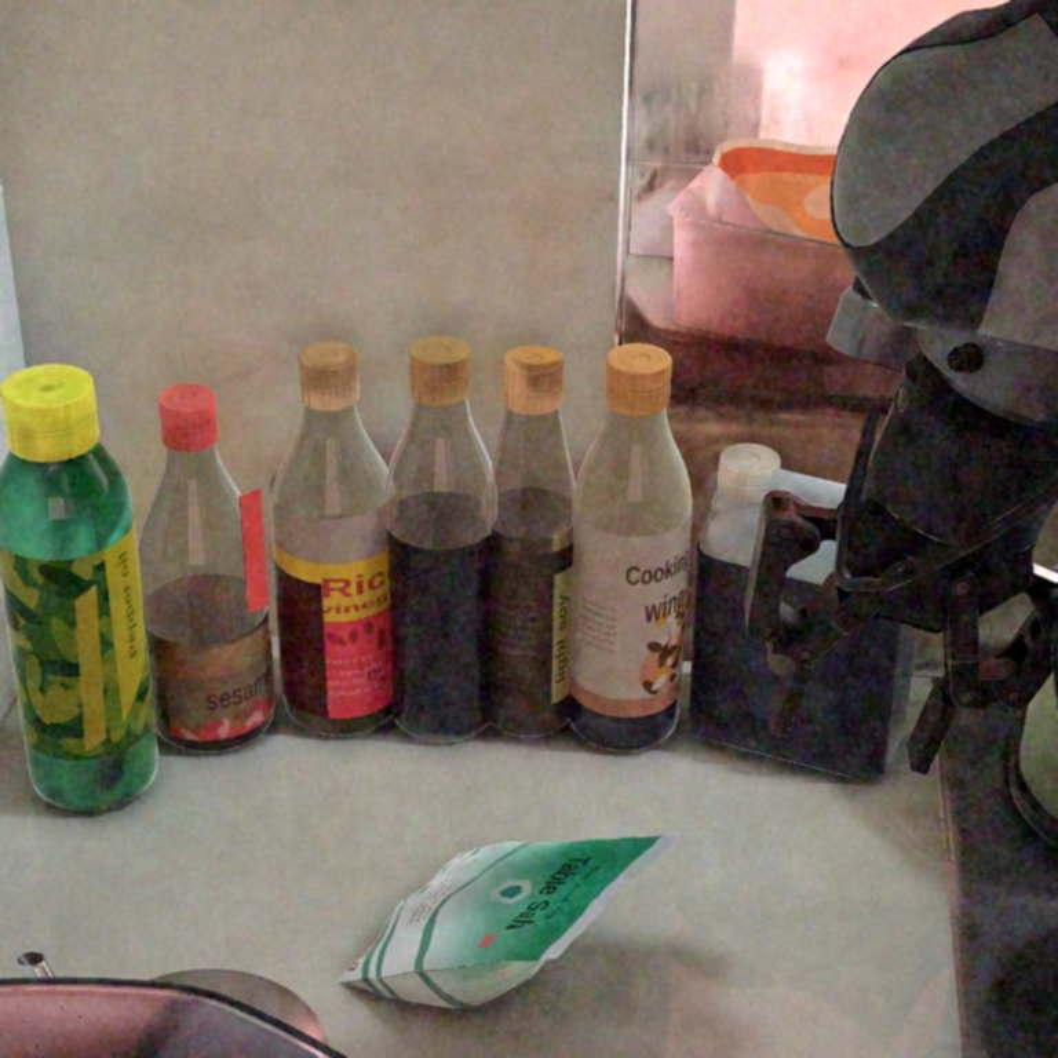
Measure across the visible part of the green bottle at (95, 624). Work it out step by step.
Actual span: about 7.1 cm
Edge pixels: (8, 634), (144, 619)
Apparent span = sqrt((144 - 8)^2 + (634 - 619)^2) = 137 px
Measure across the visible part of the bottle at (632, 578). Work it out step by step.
Actual span: about 6.4 cm
Edge pixels: (571, 577), (687, 580)
Apparent span = sqrt((687 - 571)^2 + (580 - 577)^2) = 116 px
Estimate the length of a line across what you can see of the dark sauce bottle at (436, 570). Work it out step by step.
Actual span: about 5.7 cm
Edge pixels: (388, 570), (490, 570)
Apparent span = 490 - 388 = 102 px
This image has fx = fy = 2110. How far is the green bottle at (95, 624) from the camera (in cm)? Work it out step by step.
Depth = focal length * actual span / apparent span = 2110 * 7.1 / 137 = 109.4 cm
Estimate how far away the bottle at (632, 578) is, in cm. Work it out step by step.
Depth = focal length * actual span / apparent span = 2110 * 6.4 / 116 = 116.4 cm
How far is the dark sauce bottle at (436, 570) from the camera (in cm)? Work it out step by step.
Depth = focal length * actual span / apparent span = 2110 * 5.7 / 102 = 117.9 cm
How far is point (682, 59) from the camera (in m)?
1.285
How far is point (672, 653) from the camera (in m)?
1.191
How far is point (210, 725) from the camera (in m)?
1.198
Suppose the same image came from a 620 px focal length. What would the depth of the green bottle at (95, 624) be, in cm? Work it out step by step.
Depth = focal length * actual span / apparent span = 620 * 7.1 / 137 = 32.1 cm
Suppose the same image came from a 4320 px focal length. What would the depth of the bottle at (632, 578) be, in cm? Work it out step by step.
Depth = focal length * actual span / apparent span = 4320 * 6.4 / 116 = 238.3 cm
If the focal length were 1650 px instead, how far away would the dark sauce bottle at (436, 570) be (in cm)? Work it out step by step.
Depth = focal length * actual span / apparent span = 1650 * 5.7 / 102 = 92.2 cm
